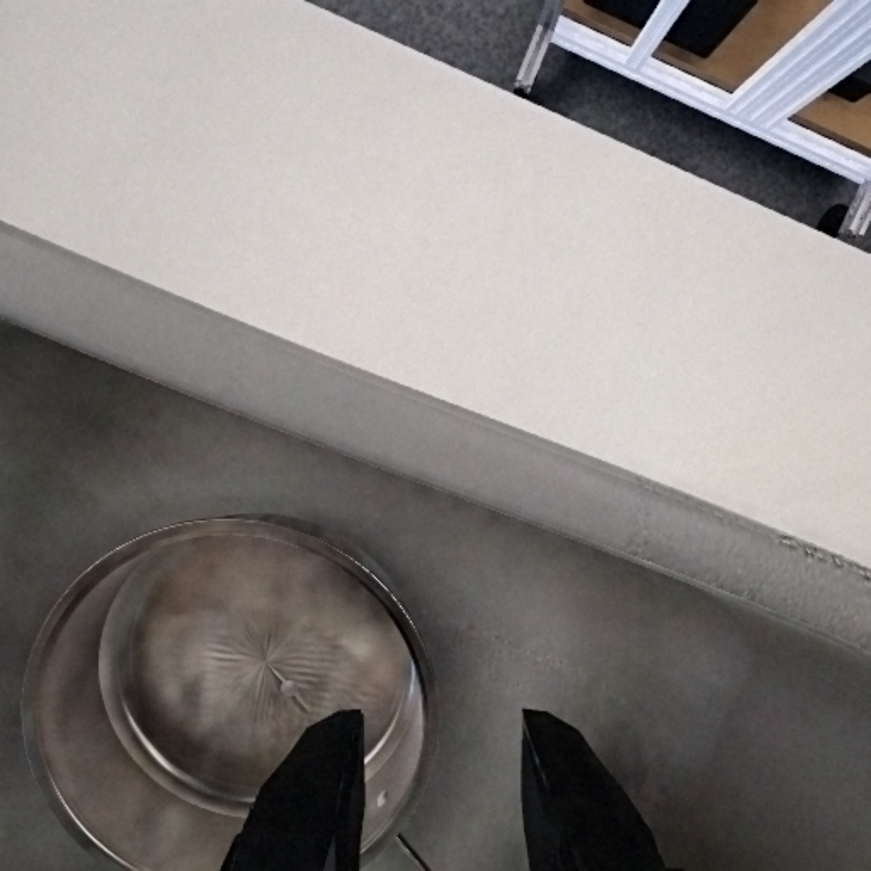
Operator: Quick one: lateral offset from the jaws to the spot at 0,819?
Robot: Approximately 12.3 cm left.
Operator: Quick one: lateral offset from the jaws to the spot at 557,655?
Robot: Approximately 3.4 cm right.
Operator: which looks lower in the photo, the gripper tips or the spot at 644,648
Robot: The gripper tips are lower in the photo.
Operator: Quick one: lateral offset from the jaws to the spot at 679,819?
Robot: Approximately 6.5 cm right.
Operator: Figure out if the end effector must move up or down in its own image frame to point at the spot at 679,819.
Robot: Needs to go down.
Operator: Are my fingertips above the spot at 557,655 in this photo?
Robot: No.
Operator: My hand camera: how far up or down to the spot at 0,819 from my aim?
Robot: 3.9 cm down relative to the gripper axis.
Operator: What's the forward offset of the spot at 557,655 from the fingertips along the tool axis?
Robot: That'd be 3.9 cm.
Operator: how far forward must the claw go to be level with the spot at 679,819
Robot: Close to 2.3 cm.
